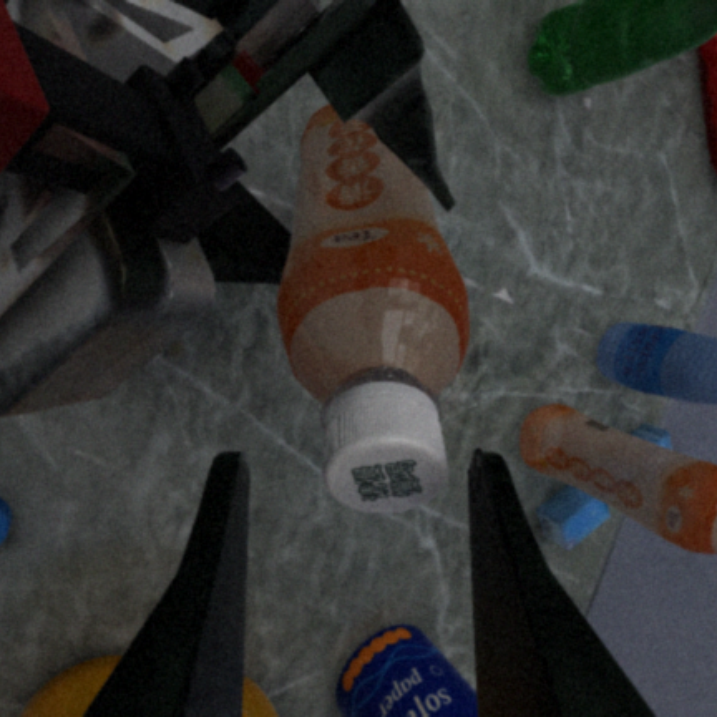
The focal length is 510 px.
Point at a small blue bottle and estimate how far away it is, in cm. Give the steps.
Pixel: (628, 359)
Edge pixels: (694, 403), (708, 335)
Apparent span = sqrt((708 - 694)^2 + (403 - 335)^2) = 69 px
Real span: about 5.9 cm
Distance = focal length * real span / apparent span = 510 * 5.9 / 69 = 43.6 cm
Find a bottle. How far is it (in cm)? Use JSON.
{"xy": [585, 445], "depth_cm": 43.1}
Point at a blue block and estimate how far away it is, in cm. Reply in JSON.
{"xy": [570, 528], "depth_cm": 50.5}
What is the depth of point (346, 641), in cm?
45.9
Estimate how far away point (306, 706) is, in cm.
45.6
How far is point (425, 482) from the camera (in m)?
0.123
